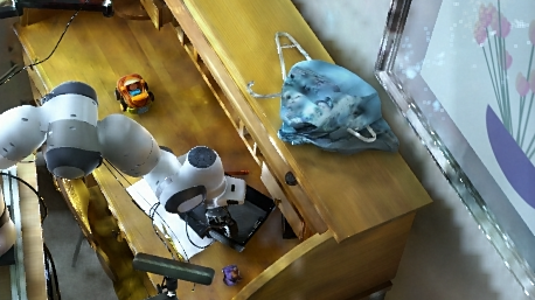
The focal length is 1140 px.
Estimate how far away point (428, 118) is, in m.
2.537
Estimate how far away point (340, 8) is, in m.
2.766
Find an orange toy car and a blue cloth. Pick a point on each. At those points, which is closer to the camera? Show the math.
Orange toy car: at (136, 85), depth ≈ 324.4 cm
Blue cloth: at (321, 92), depth ≈ 264.6 cm
Depths: 264.6 < 324.4
Closer to the camera: blue cloth
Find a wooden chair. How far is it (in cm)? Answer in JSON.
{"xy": [80, 196], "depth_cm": 343.4}
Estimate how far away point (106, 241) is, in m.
3.379
